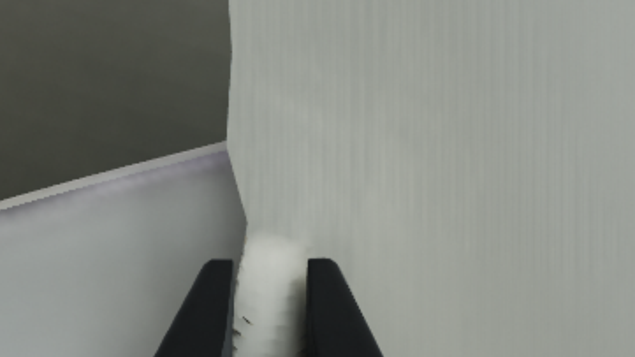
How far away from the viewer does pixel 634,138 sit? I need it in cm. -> 13.1 centimeters
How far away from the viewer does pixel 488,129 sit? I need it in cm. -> 12.5 centimeters
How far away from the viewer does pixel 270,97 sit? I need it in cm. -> 11.8 centimeters
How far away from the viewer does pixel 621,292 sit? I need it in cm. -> 13.3 centimeters
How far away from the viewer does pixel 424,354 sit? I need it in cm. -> 12.5 centimeters
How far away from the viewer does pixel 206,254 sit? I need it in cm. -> 14.8 centimeters
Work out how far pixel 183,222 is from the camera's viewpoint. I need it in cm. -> 14.8 centimeters
